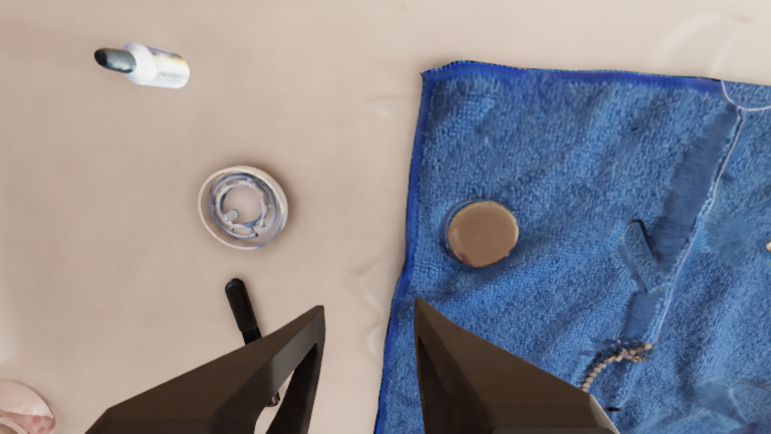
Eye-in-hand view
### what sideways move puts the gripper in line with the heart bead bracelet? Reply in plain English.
Maybe 15.1 centimetres to the right.

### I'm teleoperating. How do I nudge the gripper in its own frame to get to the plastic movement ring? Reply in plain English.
I'd say 8.0 centimetres to the left, 2.0 centimetres up and 6.7 centimetres forward.

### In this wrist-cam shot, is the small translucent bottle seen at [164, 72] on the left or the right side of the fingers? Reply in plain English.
Looks like left.

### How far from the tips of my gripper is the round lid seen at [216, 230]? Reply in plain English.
The round lid seen at [216, 230] is 11.4 centimetres away.

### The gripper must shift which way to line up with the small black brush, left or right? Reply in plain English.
Left, no doubt.

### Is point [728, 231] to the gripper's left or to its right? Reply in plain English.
It's right for point [728, 231].

